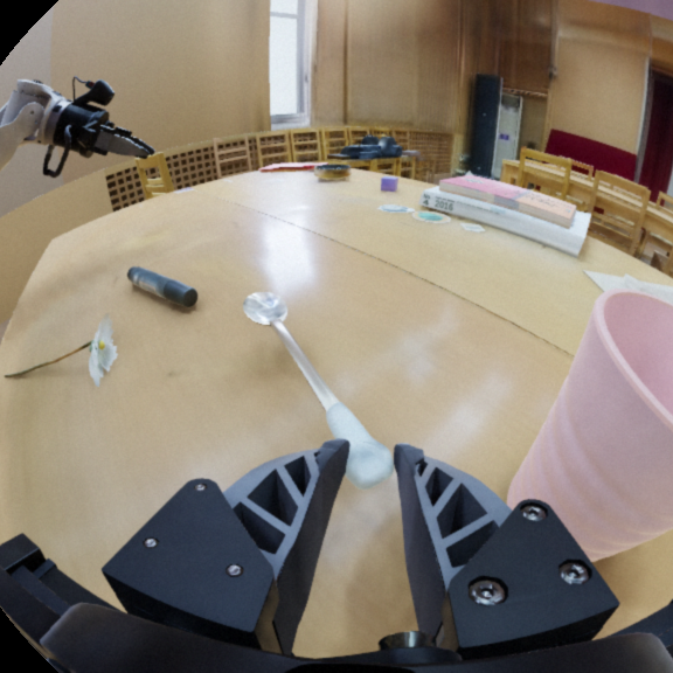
Determine the lateral and vertical displacement of the end effector required to align it with the white daisy flower at (106, 349) in the gripper's own frame. In cm, please. No need to be exact. -> 21 cm left / 3 cm up
Left/right offset of the dark marker at (146, 282) with respect to the end effector? In cm, please. No need to be exact. -> 23 cm left
How much approach distance remains between the fingertips and the dark marker at (146, 282)? In cm, please. No need to be exact. -> 15 cm
In gripper-forward terms, how far away is the white daisy flower at (106, 349) from the tips? In cm, please. No need to be exact. -> 8 cm
